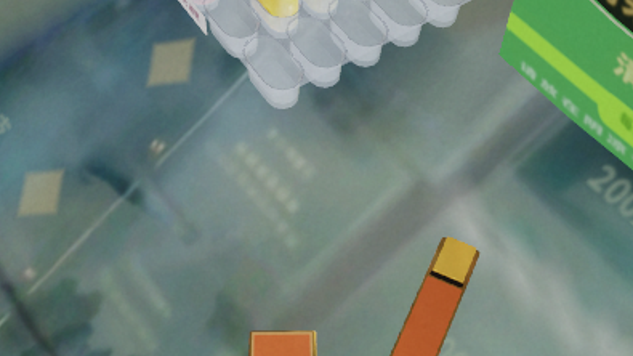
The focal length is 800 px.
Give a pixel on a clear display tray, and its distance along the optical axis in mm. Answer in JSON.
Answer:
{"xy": [332, 42], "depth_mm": 270}

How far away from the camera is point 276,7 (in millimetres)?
271

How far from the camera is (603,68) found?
24.5 cm

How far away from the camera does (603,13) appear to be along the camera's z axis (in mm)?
235

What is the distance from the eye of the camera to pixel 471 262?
0.217 metres

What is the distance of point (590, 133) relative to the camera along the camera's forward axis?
264 millimetres

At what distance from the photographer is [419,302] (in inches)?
8.26
